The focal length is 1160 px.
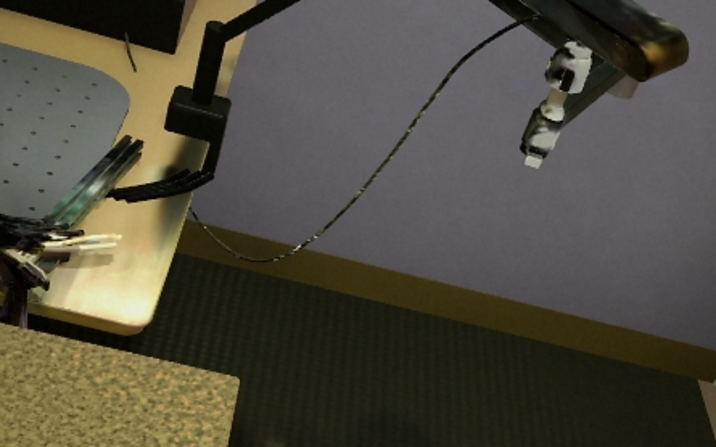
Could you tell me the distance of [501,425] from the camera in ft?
8.468

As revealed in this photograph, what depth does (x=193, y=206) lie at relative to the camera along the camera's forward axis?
8.901 feet

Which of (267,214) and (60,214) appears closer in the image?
(60,214)

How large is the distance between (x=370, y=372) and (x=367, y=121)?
1.844 feet

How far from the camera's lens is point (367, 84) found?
252.3 centimetres

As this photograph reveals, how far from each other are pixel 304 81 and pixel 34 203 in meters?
1.233

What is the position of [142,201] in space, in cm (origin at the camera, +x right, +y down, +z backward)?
(-26.2, -2.6, -142.6)

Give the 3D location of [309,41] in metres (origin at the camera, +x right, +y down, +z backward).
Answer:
(-0.101, -0.384, -2.474)

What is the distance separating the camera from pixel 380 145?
8.541 ft

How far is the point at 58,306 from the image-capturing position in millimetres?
1230

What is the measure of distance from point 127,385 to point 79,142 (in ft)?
1.462

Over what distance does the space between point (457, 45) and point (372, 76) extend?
194 millimetres

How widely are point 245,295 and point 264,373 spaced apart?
0.269m

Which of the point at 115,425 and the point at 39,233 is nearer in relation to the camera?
the point at 115,425

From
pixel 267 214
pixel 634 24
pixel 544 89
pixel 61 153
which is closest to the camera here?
pixel 634 24

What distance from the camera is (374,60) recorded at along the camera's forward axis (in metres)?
2.492

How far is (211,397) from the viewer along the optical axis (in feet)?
3.810

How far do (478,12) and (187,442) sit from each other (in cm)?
152.6

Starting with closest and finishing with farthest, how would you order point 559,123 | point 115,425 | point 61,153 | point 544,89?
point 559,123
point 115,425
point 61,153
point 544,89

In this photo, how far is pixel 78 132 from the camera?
1.501m

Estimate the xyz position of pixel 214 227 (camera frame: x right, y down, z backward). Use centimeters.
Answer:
(-33.6, 1.0, -273.9)

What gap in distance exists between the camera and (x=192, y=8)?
186.5 centimetres

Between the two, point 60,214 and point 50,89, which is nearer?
point 60,214
